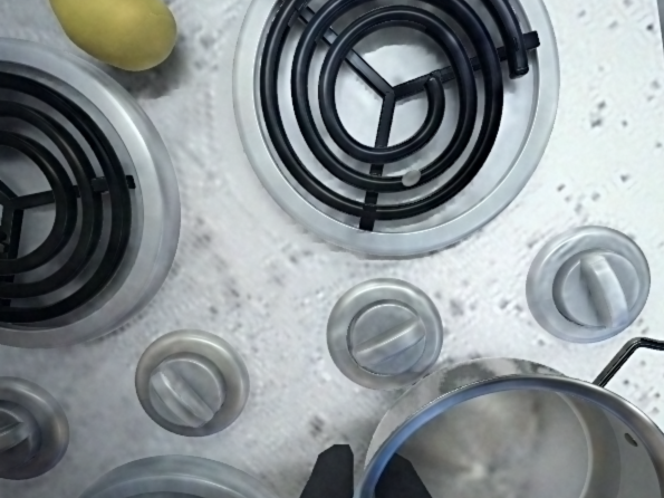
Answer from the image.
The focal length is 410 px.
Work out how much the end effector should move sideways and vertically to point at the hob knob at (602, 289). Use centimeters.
right by 9.8; up by 5.8
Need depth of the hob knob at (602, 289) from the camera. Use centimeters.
16.6
